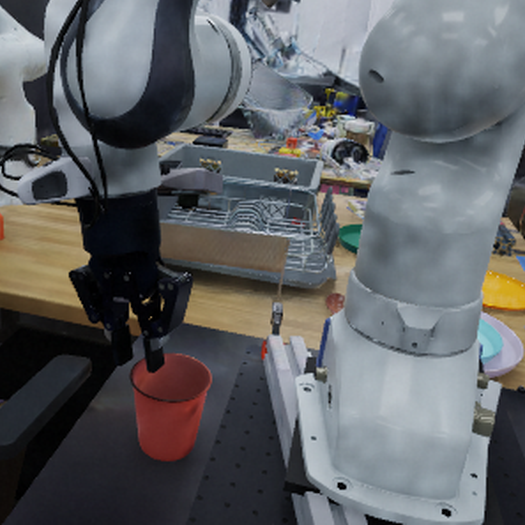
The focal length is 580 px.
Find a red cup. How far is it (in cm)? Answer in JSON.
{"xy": [168, 425], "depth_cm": 55.1}
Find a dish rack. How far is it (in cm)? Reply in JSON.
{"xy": [184, 228], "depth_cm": 101.4}
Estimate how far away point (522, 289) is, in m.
1.13
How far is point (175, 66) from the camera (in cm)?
36.5
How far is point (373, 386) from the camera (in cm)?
48.0
